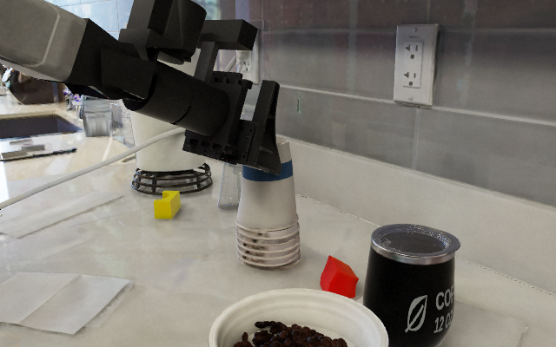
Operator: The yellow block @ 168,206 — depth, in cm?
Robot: Approx. 85.4 centimetres
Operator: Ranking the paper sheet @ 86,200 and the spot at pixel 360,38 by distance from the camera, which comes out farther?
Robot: The paper sheet @ 86,200
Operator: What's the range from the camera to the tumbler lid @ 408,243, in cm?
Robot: Approx. 48.8 centimetres
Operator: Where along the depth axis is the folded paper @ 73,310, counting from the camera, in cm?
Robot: Approx. 57.3 centimetres
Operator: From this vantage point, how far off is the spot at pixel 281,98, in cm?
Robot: Approx. 100.7 centimetres
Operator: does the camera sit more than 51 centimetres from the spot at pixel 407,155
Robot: Yes
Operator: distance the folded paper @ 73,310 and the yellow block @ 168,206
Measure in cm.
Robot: Approx. 30.3 centimetres
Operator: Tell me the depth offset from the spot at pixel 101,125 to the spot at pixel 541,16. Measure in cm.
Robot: Approx. -94.5 centimetres
